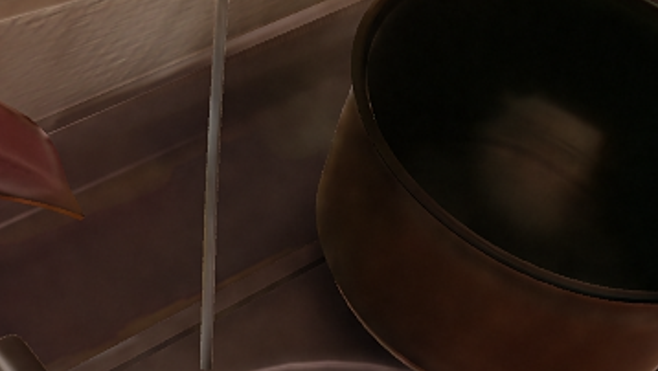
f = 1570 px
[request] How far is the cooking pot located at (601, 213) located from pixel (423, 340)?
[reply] Approximately 19.7 cm
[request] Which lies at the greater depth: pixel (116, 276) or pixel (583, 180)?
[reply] Pixel (583, 180)
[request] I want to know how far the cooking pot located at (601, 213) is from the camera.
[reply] Approximately 93.7 cm
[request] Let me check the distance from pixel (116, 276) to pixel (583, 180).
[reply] Approximately 29.5 cm
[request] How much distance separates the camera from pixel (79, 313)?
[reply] Approximately 79.9 cm
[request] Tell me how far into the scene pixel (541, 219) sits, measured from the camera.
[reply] Approximately 92.4 cm
